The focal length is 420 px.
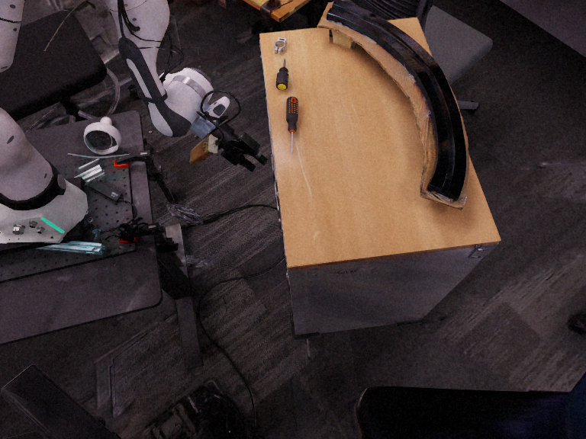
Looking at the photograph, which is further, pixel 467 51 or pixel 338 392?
pixel 467 51

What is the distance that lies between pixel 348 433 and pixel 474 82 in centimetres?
184.7

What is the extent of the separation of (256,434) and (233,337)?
1.184 ft

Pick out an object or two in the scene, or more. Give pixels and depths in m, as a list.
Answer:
- black curved track (442, 167): 0.891 m
- black screwdriver (290, 115): 1.019 m
- hand controller (104, 133): 1.160 m

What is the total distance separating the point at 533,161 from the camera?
2.017 meters

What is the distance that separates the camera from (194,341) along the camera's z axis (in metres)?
1.624

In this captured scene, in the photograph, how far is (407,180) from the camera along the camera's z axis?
961 millimetres

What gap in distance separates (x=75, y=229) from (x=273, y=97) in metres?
0.583

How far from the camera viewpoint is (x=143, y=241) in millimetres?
1046

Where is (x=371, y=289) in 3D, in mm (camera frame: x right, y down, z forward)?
(207, 185, 1101)

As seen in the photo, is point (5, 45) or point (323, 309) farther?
point (323, 309)

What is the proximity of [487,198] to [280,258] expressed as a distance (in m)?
0.995

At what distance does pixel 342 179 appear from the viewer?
96.7 centimetres

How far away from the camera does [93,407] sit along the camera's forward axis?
1.576m

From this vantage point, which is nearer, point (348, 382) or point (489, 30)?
point (348, 382)

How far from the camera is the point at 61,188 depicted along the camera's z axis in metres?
0.935

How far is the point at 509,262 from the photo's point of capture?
179.1 cm

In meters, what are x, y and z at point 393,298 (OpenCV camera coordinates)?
(0.287, 0.226, 1.203)
